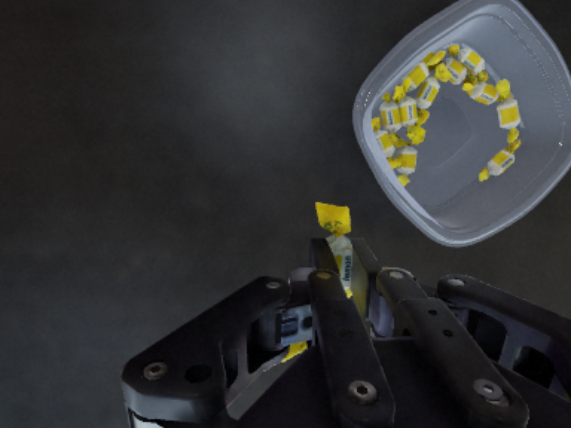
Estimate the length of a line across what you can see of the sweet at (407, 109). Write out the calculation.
Physical span ≈ 5.3 cm
Opposite edges: (399, 86), (419, 144)
Apparent span = √((419 - 399)² + (144 - 86)²) = 61 px
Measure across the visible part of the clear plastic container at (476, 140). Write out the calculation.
Physical span ≈ 17.4 cm
Opposite edges: (378, 182), (563, 59)
Apparent span = √((563 - 378)² + (182 - 59)²) = 222 px
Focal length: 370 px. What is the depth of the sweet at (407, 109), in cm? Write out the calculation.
Distance = focal length × physical span / apparent span = 370 × 5.3 / 61 = 32.1 cm
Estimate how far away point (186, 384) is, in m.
0.078
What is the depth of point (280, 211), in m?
0.349
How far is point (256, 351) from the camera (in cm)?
12.3
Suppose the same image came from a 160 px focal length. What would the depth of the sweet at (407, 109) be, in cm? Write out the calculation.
Distance = focal length × physical span / apparent span = 160 × 5.3 / 61 = 13.9 cm
